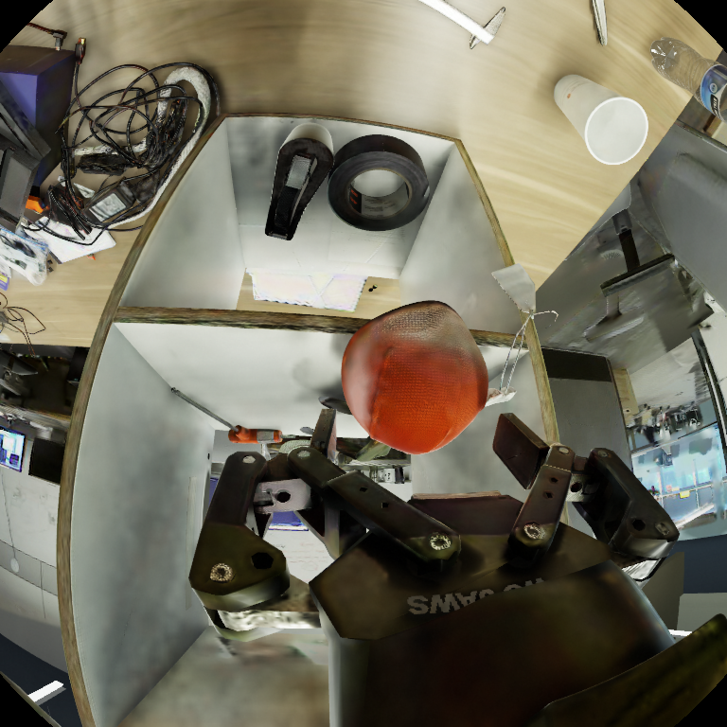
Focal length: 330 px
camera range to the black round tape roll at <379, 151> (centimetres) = 31.5
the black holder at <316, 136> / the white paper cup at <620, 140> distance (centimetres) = 35.3
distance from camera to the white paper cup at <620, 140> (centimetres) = 23.6
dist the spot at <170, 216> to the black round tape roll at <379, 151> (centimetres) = 22.9
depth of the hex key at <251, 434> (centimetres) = 40.8
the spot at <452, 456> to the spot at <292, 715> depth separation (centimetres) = 18.1
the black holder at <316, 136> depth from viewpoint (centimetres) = 28.9
